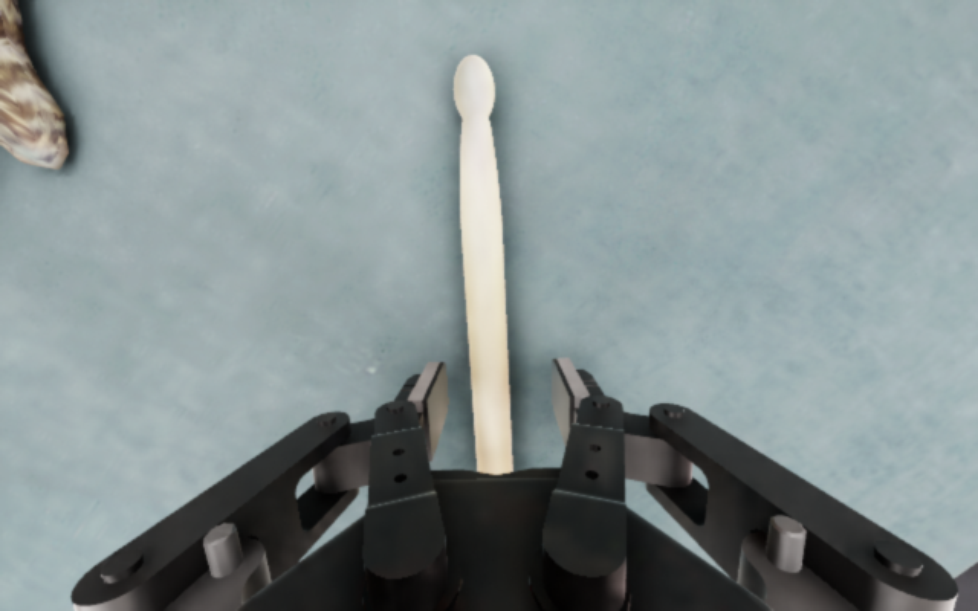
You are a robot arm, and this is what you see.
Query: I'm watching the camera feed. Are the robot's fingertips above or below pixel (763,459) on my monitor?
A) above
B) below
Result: A
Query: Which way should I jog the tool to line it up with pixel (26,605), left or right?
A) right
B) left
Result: B
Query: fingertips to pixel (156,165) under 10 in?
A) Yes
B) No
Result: A
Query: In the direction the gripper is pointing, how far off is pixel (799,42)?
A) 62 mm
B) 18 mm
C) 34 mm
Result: B
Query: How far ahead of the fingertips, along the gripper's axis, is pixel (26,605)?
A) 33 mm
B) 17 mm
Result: B
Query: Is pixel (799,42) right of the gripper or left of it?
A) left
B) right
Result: B
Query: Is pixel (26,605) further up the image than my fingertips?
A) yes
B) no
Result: B
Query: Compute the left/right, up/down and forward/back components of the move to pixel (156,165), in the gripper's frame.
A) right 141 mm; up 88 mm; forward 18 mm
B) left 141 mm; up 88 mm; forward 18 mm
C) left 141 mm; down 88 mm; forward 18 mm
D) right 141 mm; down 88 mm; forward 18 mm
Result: B
